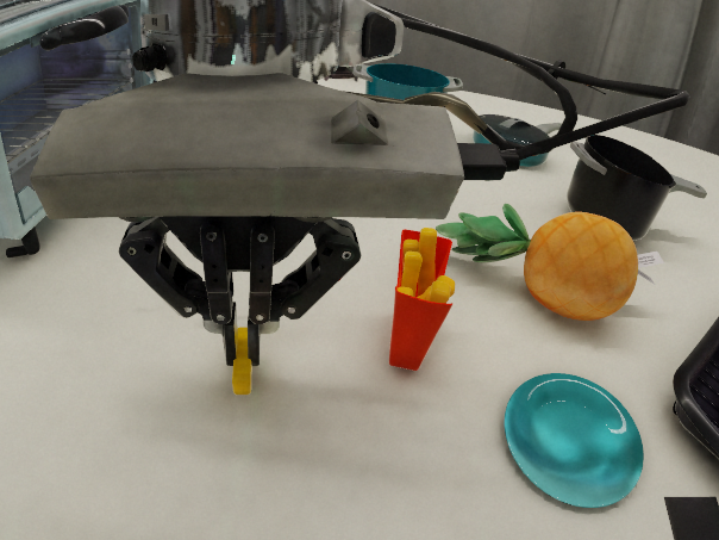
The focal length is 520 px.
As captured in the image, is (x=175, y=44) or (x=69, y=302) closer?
(x=175, y=44)

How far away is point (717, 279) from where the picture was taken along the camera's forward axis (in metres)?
0.508

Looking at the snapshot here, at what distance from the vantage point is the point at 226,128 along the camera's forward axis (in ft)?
0.492

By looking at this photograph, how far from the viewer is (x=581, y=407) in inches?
13.09

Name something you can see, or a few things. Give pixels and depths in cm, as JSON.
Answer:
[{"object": "orange plush pineapple", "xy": [575, 278], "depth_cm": 37.5}, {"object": "teal plate", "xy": [605, 466], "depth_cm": 29.3}, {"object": "black saucepan", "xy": [613, 188], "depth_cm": 50.0}]

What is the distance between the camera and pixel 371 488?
0.889ft

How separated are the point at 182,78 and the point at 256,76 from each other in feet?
0.090

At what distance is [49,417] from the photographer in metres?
0.275

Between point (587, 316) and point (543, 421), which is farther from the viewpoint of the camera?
point (587, 316)

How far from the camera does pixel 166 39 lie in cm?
17.5

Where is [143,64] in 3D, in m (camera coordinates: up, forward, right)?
(0.079, 0.174, -0.080)

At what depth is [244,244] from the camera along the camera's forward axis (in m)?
0.261

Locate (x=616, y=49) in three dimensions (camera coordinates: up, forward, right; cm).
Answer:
(49.7, 98.4, 57.2)

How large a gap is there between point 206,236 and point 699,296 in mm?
498

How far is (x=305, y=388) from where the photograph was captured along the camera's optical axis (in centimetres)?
32.5

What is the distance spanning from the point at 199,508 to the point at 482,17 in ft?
3.428

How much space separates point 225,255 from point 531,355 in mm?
240
